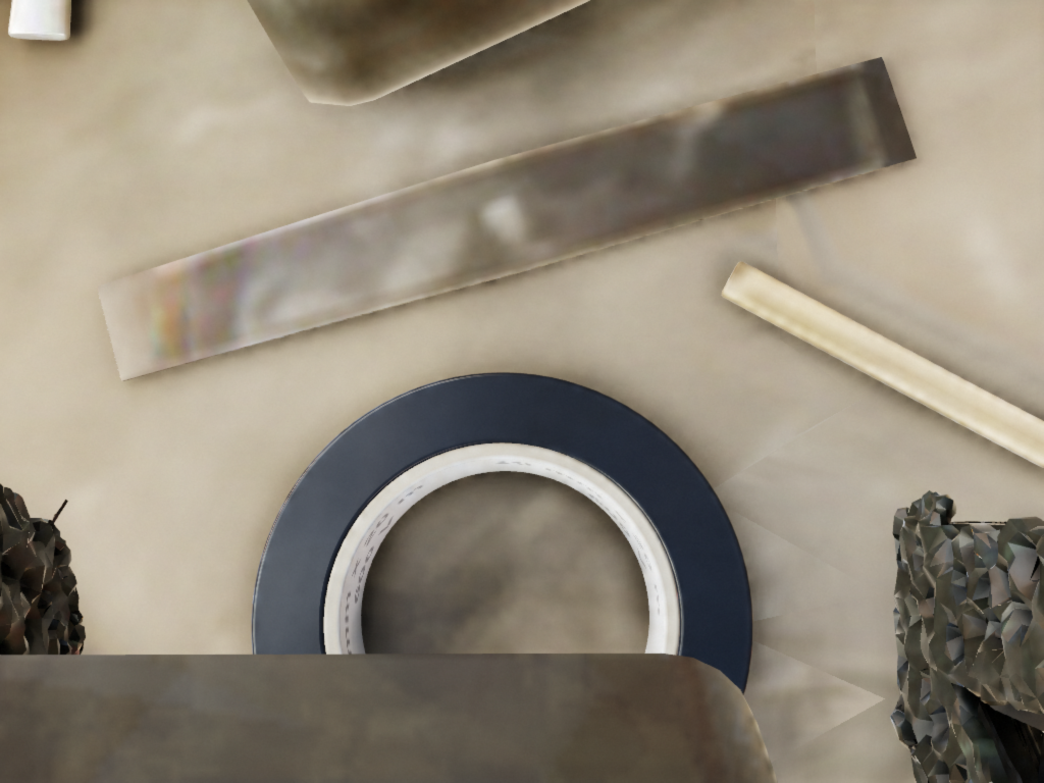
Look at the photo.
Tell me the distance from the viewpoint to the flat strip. About 163mm.
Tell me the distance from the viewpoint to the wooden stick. About 161mm.
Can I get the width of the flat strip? That'd be about 16mm.
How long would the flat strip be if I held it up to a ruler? I'd put the flat strip at 108mm.
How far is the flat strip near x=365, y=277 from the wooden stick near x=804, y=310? Looks like 57mm.
